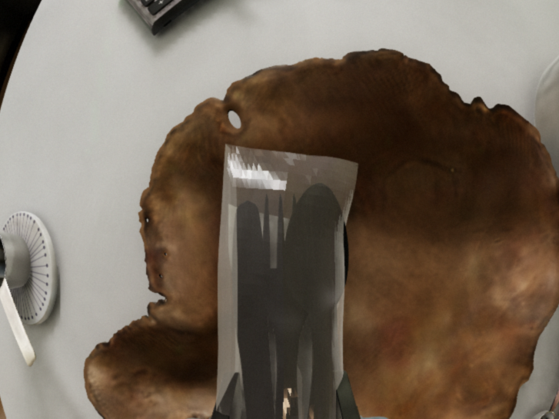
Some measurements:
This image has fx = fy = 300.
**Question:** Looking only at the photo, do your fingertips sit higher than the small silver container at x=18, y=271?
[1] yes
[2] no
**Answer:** 2

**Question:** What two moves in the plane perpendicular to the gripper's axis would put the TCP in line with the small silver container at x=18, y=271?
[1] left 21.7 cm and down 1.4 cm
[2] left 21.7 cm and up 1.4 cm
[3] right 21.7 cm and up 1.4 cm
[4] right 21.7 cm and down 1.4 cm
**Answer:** 2

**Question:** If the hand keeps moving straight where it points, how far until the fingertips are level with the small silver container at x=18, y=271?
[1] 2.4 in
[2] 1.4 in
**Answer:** 1

